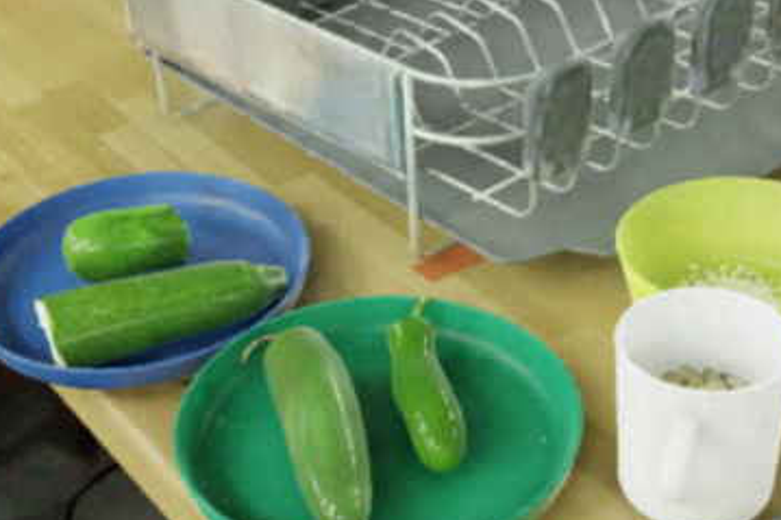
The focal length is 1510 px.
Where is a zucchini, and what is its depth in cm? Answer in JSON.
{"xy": [131, 301], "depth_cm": 75.3}
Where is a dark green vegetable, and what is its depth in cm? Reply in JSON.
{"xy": [423, 384], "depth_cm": 69.4}
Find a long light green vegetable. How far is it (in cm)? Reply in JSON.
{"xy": [316, 425], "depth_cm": 66.2}
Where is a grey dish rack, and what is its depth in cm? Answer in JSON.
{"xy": [290, 75], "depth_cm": 83.4}
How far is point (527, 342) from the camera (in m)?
0.729
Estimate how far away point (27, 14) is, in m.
1.147
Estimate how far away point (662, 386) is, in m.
0.597
